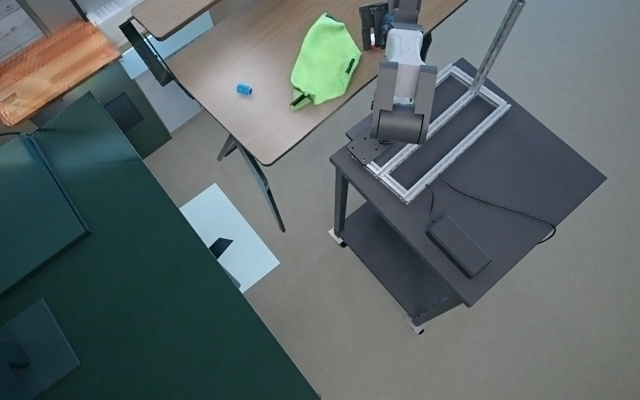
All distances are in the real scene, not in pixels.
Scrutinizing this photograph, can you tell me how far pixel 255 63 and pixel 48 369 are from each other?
881mm

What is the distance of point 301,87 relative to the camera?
108.1 centimetres

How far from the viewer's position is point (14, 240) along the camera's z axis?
1.051 meters

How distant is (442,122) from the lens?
1065mm

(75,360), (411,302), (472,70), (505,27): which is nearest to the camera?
(505,27)

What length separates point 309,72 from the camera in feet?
3.761

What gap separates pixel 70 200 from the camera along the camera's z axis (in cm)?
110.3

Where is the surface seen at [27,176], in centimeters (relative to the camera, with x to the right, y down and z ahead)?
(-75.3, -6.0, 111.4)

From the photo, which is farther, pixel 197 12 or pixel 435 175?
pixel 197 12

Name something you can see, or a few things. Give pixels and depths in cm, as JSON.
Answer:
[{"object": "green cloth", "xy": [318, 78], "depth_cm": 113.8}]

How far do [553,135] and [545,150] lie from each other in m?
0.047

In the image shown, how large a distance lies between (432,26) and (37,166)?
3.673ft

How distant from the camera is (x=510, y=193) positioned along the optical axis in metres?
1.016

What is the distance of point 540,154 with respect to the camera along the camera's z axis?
3.452 feet

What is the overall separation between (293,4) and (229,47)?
22.7 cm

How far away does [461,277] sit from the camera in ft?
3.103

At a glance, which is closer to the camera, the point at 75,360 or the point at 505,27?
the point at 505,27

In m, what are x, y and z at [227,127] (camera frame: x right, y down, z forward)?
(-0.233, -0.182, 1.091)
